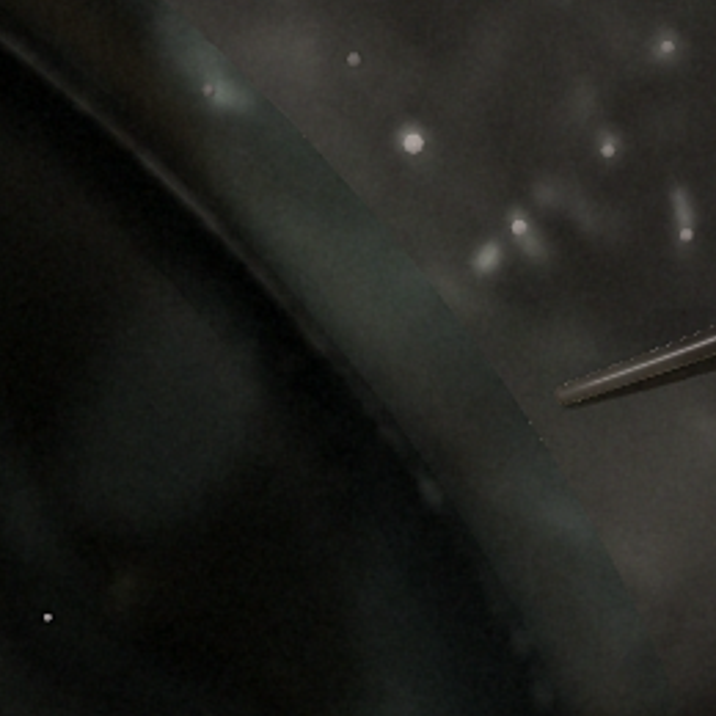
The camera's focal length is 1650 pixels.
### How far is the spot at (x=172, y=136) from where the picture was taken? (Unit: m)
0.203

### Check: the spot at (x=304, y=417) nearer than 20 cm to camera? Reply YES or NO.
NO

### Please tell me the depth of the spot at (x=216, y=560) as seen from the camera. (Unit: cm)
35.5

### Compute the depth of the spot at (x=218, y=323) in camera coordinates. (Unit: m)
0.307

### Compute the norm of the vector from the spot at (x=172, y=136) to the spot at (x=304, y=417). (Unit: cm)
11.0

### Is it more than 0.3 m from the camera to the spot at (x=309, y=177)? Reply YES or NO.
NO

